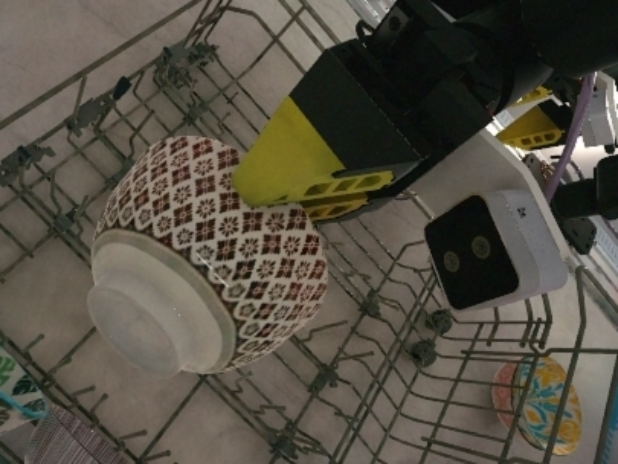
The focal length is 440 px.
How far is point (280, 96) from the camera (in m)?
0.593
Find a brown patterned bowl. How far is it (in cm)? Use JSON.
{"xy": [159, 246], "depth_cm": 16.4}
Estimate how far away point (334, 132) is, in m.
0.164
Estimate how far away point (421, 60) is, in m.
0.174
